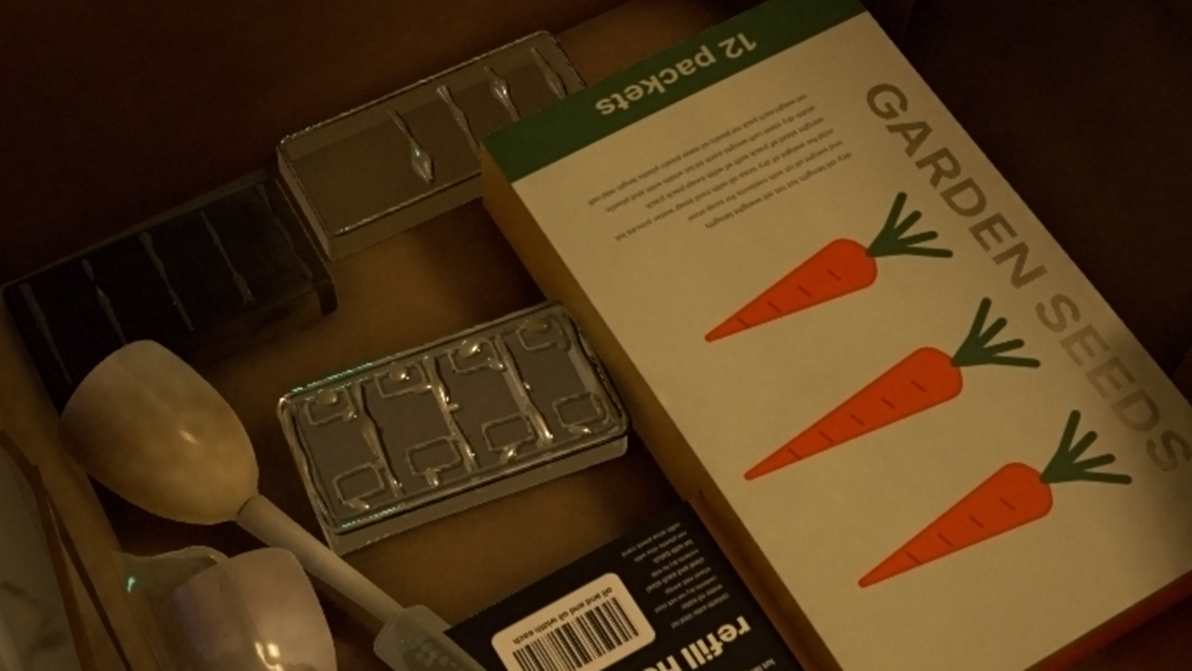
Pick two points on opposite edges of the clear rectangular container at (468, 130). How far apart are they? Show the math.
Actual span ≈ 8.6 cm
Edges: (298, 204), (584, 81)
Apparent span = √((584 - 298)² + (204 - 81)²) = 311 px
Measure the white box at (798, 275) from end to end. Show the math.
Actual span ≈ 19.1 cm
Edges: (633, 64), (1094, 651)
Apparent span = √((1094 - 633)² + (651 - 64)²) = 746 px
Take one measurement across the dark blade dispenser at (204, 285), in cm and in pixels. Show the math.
Actual span ≈ 7.8 cm
Edges: (31, 358), (312, 240)
Apparent span = √((312 - 31)² + (358 - 240)²) = 305 px
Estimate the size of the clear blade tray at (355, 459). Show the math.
Actual span ≈ 8.1 cm
Edges: (301, 477), (606, 369)
Apparent span = √((606 - 301)² + (477 - 369)²) = 324 px
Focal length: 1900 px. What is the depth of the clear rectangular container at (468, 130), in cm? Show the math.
Distance = focal length × actual span / apparent span = 1900 × 8.6 / 311 = 52.5 cm
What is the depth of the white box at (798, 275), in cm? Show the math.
Distance = focal length × actual span / apparent span = 1900 × 19.1 / 746 = 48.6 cm
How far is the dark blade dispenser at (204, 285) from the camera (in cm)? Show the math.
Distance = focal length × actual span / apparent span = 1900 × 7.8 / 305 = 48.6 cm
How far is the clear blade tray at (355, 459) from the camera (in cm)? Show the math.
Distance = focal length × actual span / apparent span = 1900 × 8.1 / 324 = 47.5 cm
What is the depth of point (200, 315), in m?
0.49
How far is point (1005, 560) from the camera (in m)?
0.44
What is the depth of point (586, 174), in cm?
48.6
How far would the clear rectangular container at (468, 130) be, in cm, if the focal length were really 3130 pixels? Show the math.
Distance = focal length × actual span / apparent span = 3130 × 8.6 / 311 = 86.6 cm
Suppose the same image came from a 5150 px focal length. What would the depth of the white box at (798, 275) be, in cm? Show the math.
Distance = focal length × actual span / apparent span = 5150 × 19.1 / 746 = 131.9 cm
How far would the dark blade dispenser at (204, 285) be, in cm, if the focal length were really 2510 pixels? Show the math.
Distance = focal length × actual span / apparent span = 2510 × 7.8 / 305 = 64.2 cm
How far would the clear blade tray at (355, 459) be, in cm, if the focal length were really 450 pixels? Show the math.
Distance = focal length × actual span / apparent span = 450 × 8.1 / 324 = 11.2 cm
